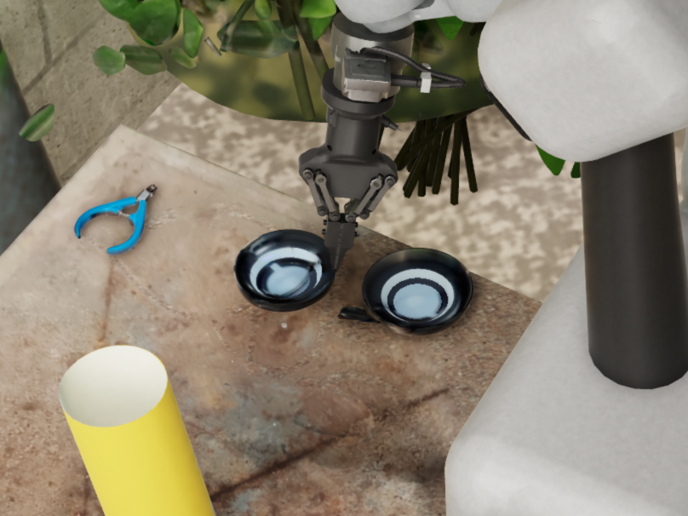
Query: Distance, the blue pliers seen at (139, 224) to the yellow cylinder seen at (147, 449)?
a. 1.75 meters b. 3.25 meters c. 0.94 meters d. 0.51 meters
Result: d
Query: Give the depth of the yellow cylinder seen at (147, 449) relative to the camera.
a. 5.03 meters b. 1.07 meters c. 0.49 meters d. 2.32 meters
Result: d
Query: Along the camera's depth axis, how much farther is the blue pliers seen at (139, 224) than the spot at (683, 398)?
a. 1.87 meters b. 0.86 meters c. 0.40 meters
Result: b
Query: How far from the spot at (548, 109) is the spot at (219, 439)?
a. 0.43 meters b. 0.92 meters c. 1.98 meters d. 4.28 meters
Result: b
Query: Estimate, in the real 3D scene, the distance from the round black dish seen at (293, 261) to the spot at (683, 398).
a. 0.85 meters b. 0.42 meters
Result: a
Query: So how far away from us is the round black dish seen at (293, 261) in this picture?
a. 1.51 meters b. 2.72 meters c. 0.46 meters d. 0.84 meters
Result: b
